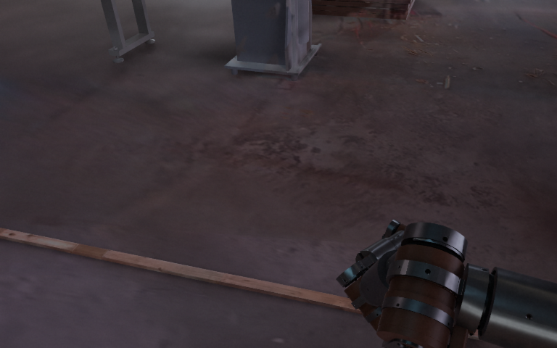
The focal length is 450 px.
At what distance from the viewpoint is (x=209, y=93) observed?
9.191 ft

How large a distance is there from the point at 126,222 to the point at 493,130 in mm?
1830

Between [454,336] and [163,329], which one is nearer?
[454,336]

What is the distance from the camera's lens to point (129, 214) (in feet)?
6.115

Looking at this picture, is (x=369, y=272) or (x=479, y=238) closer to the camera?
(x=369, y=272)

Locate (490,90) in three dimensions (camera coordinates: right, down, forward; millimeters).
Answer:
(1266, -500, 2662)

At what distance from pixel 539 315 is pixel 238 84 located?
8.393 ft

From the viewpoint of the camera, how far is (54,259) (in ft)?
5.479

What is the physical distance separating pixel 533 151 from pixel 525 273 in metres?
0.835

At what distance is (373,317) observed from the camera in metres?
0.900

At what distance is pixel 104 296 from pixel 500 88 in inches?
95.73

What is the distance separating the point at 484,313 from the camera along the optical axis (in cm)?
53.7

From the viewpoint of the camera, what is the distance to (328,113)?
2.514 metres

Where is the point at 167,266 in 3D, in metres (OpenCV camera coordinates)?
(-0.395, 0.330, 1.593)

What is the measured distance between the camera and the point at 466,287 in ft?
1.760

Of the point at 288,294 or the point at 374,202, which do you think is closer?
the point at 288,294

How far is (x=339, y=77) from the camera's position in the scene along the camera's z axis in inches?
114.71

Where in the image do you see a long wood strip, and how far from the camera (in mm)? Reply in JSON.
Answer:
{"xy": [82, 248], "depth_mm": 1688}
